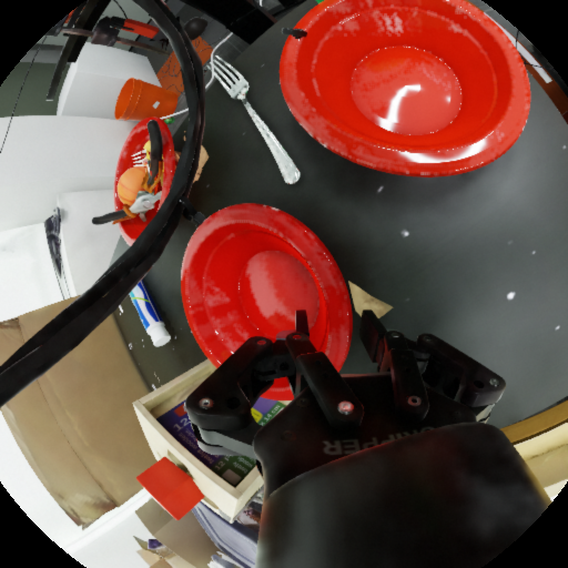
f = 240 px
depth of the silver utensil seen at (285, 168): 0.195 m
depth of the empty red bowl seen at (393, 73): 0.125 m
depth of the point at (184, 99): 1.168 m
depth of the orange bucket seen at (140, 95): 0.951 m
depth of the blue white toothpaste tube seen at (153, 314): 0.337 m
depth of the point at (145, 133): 0.232 m
